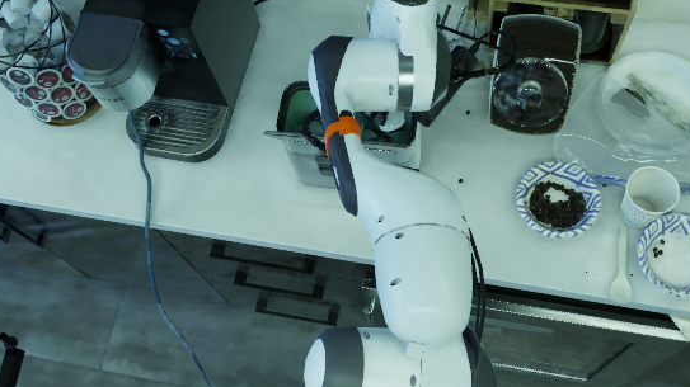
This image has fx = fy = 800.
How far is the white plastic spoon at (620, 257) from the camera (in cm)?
147.7
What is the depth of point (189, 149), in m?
1.580
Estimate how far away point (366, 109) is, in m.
1.045
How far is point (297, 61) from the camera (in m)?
1.683
